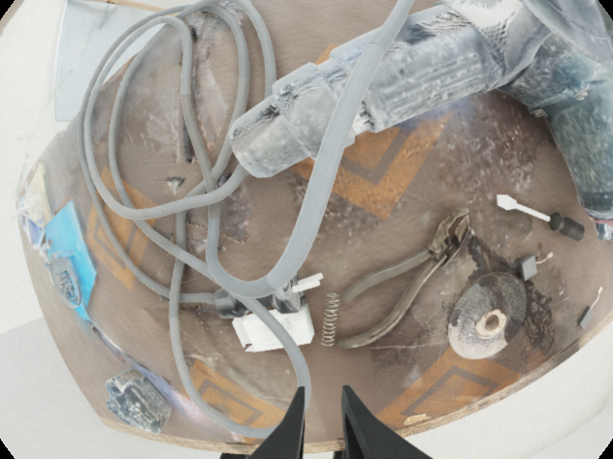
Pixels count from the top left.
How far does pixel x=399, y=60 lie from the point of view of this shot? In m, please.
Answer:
0.106
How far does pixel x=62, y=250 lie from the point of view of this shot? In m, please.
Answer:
0.261
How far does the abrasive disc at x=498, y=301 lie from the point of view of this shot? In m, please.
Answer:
0.165
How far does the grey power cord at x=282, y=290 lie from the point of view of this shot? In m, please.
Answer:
0.170
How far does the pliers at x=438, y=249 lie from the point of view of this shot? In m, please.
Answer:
0.167
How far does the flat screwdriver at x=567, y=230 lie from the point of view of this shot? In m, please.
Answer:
0.134
